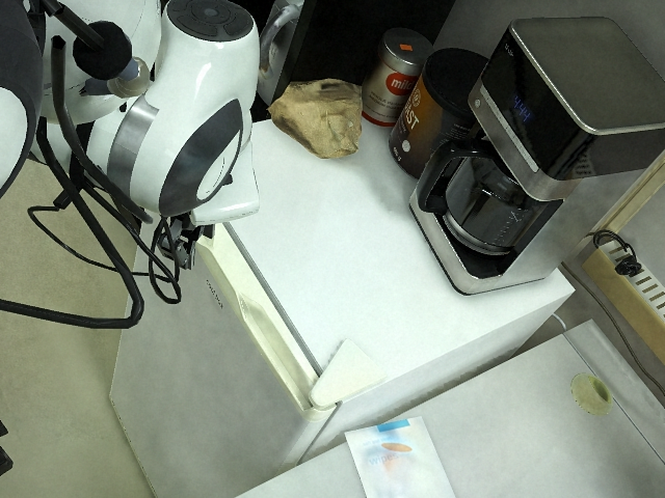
<question>Tell me the distance from the viewpoint to the spot at pixel <572, 385>. Round it.</question>
<answer>1.3 m</answer>
<question>Tell me the depth offset from the coffeemaker @ <581, 95> to the black power cord @ <622, 268>. Round it.</question>
<answer>0.3 m</answer>
<question>Please tell me the depth of the spot at pixel <361, 113> as seen from the camera. Round it.</question>
<answer>1.3 m</answer>
